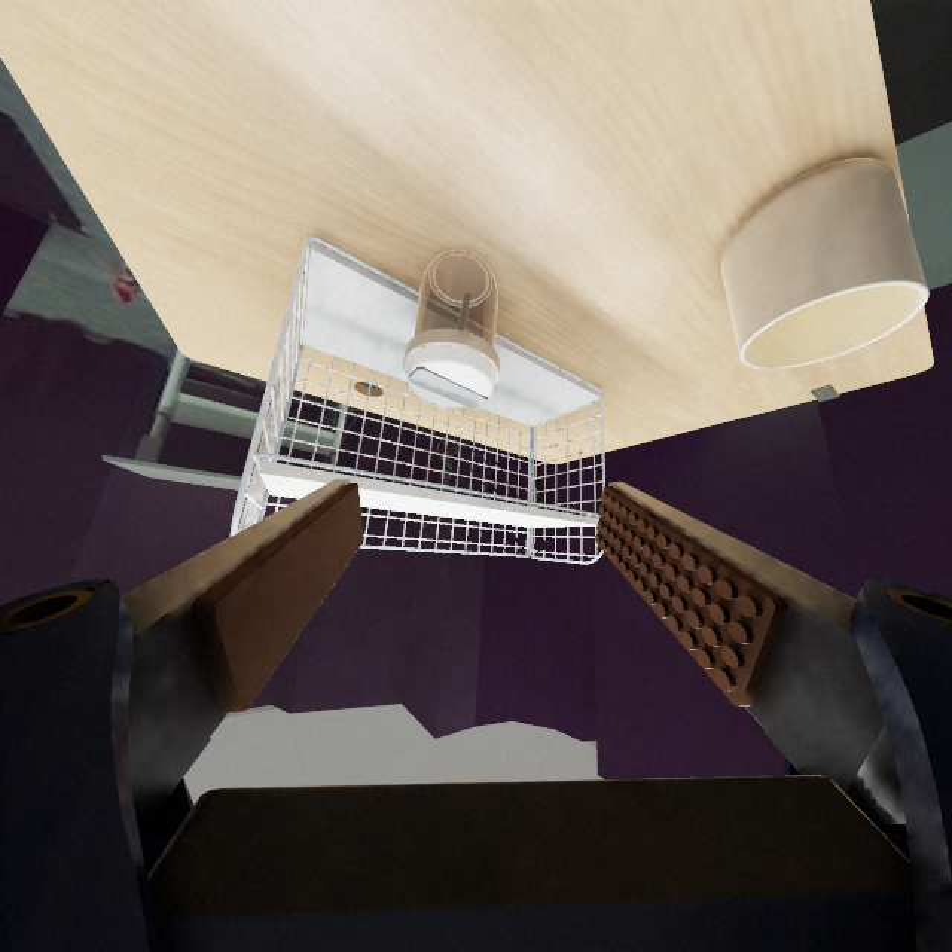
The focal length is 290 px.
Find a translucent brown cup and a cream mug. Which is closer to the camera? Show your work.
Translucent brown cup: at (460, 305), depth: about 22.5 cm
Cream mug: at (805, 265), depth: about 17.1 cm
Compare the depths: 17.1 < 22.5
Closer to the camera: cream mug
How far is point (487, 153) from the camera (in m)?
0.185
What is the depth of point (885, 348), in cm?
32.0
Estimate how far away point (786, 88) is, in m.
0.151
